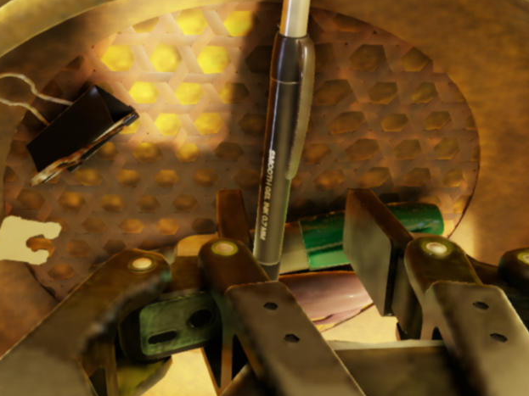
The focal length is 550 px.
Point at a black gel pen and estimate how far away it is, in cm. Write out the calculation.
Position in the image: (283, 143)
Edges: (265, 128), (305, 132)
Size in the image = √((305 − 265)² + (132 − 128)²) = 40 px
Real size ≈ 1.2 cm
Depth = focal length × real size ÷ size in the image = 550 × 1.2 ÷ 40 = 16.5 cm
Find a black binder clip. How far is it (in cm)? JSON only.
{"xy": [78, 135], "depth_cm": 17.0}
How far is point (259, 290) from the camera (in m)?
0.098
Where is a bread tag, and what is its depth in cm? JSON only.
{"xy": [7, 248], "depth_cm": 21.3}
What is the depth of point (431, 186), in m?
0.209
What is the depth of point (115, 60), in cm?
16.9
